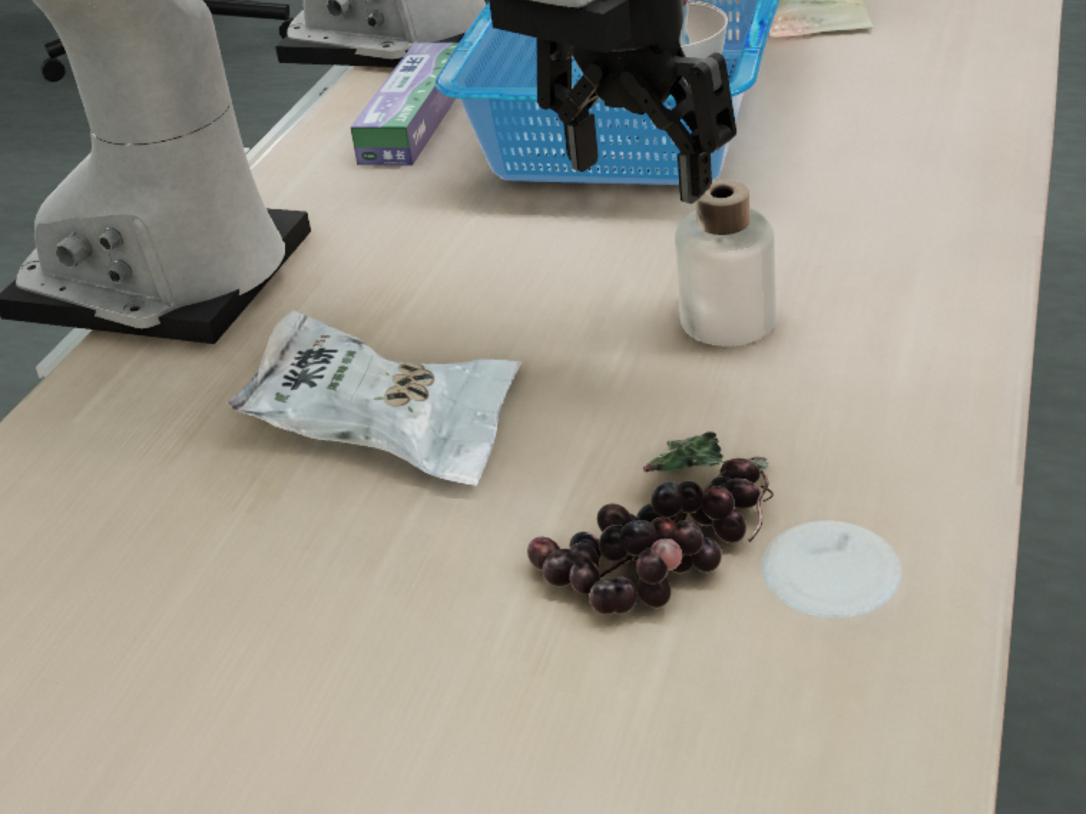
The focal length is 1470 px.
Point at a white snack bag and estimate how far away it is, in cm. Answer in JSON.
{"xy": [323, 376], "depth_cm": 101.9}
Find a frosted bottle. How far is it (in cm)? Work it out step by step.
Position in the image: (722, 293)
Edge pixels: (677, 279), (774, 276)
Span in pixels = √((774 - 677)² + (279 - 276)²) = 97 px
True span ≈ 6.8 cm
Depth = focal length · true span / span in pixels = 1470 · 6.8 / 97 = 103.1 cm
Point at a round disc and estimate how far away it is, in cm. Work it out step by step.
Position in the image: (813, 562)
Edge pixels: (761, 568), (901, 568)
Span in pixels = 901 - 761 = 140 px
True span ≈ 7.9 cm
Depth = focal length · true span / span in pixels = 1470 · 7.9 / 140 = 83.0 cm
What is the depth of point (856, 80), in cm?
139.3
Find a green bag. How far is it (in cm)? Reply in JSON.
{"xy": [810, 2], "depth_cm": 152.3}
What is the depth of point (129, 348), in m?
1.144
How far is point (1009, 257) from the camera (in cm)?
110.3
